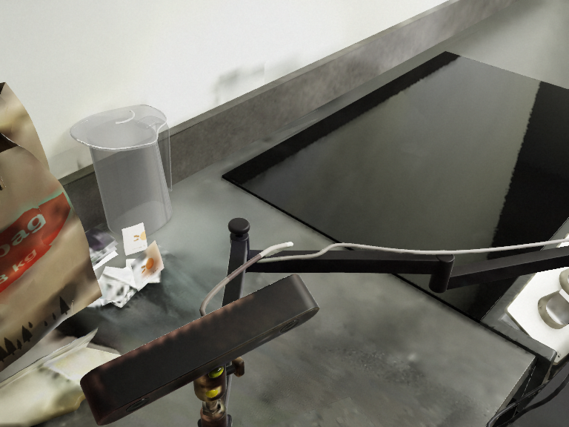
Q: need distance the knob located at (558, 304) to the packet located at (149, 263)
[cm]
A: 57.3 centimeters
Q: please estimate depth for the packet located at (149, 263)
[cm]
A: 83.9 centimeters
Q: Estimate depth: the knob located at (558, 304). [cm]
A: 80.7 centimeters
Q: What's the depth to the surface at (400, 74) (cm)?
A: 142.4 centimeters
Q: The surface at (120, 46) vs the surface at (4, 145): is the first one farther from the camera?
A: yes
